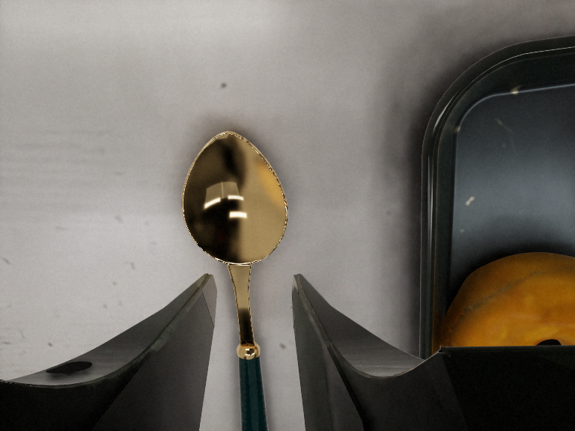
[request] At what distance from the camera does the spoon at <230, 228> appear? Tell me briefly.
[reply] Close to 178 mm.
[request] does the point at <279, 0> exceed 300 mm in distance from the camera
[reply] no
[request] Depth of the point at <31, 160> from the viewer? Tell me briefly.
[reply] Roughly 168 mm.
